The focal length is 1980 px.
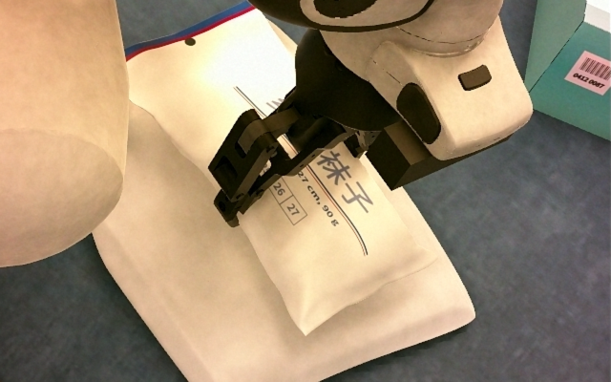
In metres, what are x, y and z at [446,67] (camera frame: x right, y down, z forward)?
(0.073, -0.064, 1.029)

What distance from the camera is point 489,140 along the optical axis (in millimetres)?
1038

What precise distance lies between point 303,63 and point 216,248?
5.93 inches

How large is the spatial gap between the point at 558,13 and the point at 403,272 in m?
0.288

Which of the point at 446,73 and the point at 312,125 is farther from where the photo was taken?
the point at 312,125

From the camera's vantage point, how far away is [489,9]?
101.7 cm

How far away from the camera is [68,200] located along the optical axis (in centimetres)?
74.8

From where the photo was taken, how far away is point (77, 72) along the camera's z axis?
0.750m

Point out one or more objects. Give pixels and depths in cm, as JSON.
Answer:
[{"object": "white printed bag", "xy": [300, 230], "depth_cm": 115.0}]

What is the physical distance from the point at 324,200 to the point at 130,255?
118mm

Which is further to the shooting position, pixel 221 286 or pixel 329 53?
pixel 221 286

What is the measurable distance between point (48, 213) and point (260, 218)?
410 mm

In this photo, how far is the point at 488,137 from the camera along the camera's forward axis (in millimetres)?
1034

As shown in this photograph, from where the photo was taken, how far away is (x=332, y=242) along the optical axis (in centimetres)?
115.2

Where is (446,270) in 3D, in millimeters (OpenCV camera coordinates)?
(89, 50, 1249)

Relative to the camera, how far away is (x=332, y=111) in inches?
42.59

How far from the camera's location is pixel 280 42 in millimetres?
1243

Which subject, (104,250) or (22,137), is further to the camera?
(104,250)
